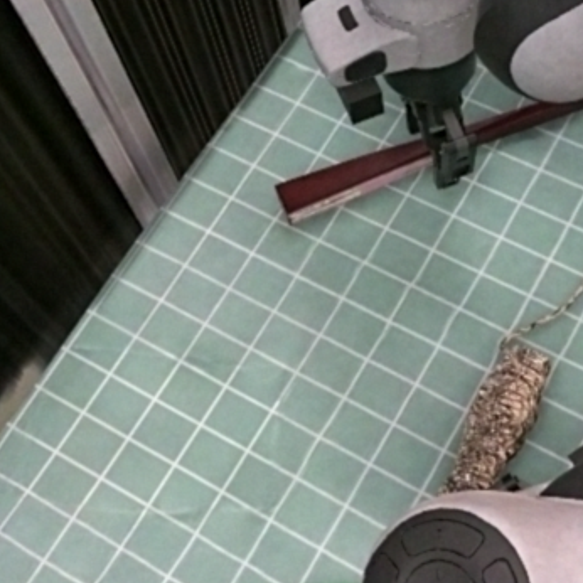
[request] 10 inches — is the long dark red bar seen at 339,182 closer than that to the camera? Return a boolean.
[reply] false
[request] Need depth of the spot at 449,113 from the camera. Tell me briefly.
[reply] I'd say 30.1 inches.
[request] I'm wondering how far the spot at 105,288 is from the long dark red bar seen at 339,182. Tell me briefly.
[reply] About 8.8 inches, straight-line.
[request] Estimate how far from the lens the spot at 391,229 is. Tell me briefly.
[reply] The camera is 34.0 inches from the spot at 391,229.
[request] The spot at 390,388 is how far from the camera? Tell me briefly.
[reply] 31.5 inches.
[request] Report the point-to-point distance between the spot at 390,388 and the spot at 312,302. Tell me briefly.
[reply] Around 4.1 inches.
[request] In this picture, how far from the camera is the spot at 312,302? Tell me briefly.
[reply] Maybe 33.3 inches.
[request] Is the spot at 187,231 farther from the camera than the spot at 320,509? Return a boolean.
[reply] true
